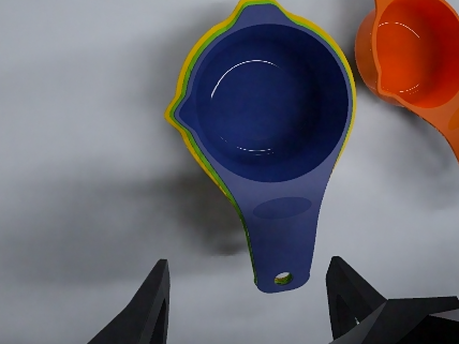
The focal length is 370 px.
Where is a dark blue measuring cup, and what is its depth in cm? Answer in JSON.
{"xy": [294, 103], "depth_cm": 20.0}
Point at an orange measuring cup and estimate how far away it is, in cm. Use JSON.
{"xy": [418, 40], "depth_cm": 20.7}
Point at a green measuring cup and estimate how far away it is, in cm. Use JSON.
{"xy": [204, 44], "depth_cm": 15.4}
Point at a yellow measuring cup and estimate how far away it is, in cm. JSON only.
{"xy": [186, 140], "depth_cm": 16.4}
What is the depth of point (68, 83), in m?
0.208
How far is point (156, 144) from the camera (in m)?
0.217
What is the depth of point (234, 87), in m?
0.198
